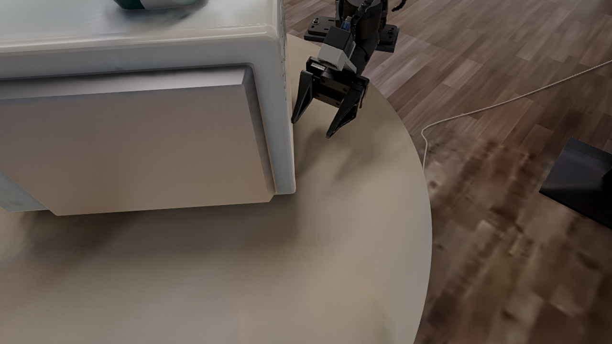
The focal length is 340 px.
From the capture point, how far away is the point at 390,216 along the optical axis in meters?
0.504

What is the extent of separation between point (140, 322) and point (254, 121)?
29.2 cm

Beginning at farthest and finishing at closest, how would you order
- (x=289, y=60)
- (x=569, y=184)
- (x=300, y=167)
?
1. (x=569, y=184)
2. (x=289, y=60)
3. (x=300, y=167)

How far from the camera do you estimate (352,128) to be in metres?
0.616

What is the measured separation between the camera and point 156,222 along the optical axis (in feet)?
1.676

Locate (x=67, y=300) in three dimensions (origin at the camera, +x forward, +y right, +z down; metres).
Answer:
(0.444, -0.311, 0.168)

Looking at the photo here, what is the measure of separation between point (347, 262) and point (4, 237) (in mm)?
506

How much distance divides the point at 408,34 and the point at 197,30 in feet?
7.073

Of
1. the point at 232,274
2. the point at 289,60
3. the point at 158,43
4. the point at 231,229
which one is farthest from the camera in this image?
the point at 289,60

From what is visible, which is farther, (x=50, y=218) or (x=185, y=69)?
(x=50, y=218)

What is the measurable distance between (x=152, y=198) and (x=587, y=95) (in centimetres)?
217.9

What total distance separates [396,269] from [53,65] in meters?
0.444

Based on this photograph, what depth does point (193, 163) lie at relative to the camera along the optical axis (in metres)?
0.402

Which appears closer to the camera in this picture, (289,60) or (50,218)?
(50,218)

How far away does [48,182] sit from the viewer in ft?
1.361

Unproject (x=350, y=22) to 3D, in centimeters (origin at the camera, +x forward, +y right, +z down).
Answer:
(44.8, 5.8, -19.7)

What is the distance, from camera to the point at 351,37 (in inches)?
17.23

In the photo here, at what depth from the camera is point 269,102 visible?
36.4cm

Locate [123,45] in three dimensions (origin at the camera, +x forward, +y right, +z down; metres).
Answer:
(0.303, -0.163, -0.113)

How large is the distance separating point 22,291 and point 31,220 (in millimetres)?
115

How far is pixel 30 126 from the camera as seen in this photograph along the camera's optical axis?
343mm

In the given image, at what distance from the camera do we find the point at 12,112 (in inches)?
12.87

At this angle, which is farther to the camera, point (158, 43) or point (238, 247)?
point (238, 247)
